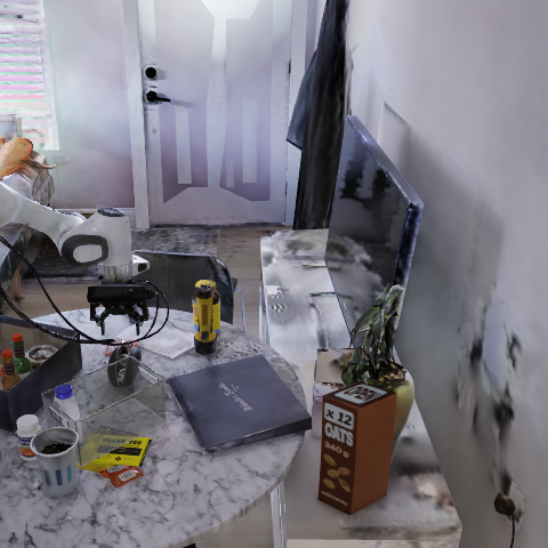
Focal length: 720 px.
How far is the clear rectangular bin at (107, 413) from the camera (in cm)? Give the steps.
True size: about 19.3 cm
Edge pixels: (91, 372), (126, 442)
Size in the image = sqrt((126 - 91)^2 + (442 - 372)^2) = 78 px
Distance = focal length * true size / size in the image = 720 * 19.3 / 78 = 178.2 cm
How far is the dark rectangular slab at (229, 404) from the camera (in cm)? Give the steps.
True size: about 27.9 cm
Edge pixels: (183, 415), (290, 390)
Size in the image = sqrt((290 - 183)^2 + (415 - 390)^2) = 110 px
Distance = focal length * true size / size in the image = 720 * 27.9 / 110 = 182.6 cm
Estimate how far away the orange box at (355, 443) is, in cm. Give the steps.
True size: about 31.8 cm
Edge pixels: (350, 515), (360, 381)
Size in the image = sqrt((360 - 350)^2 + (515 - 381)^2) = 134 px
Distance = focal length * true size / size in the image = 720 * 31.8 / 134 = 170.9 cm
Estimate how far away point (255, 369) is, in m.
1.94
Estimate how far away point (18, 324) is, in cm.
201.7
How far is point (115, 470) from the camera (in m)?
1.61
